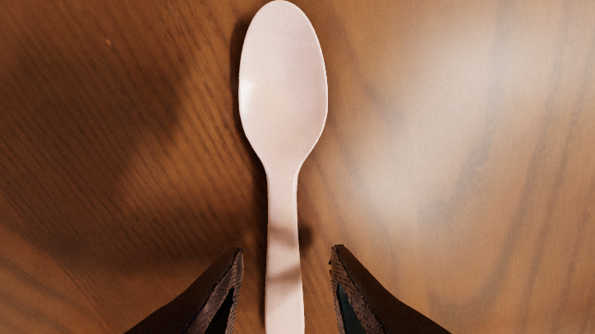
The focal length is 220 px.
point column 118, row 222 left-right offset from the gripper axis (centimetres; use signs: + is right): -8
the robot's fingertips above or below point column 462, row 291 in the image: above
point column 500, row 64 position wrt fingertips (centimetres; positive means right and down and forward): 8, -8, 2
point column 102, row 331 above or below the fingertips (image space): below
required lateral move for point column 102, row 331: left
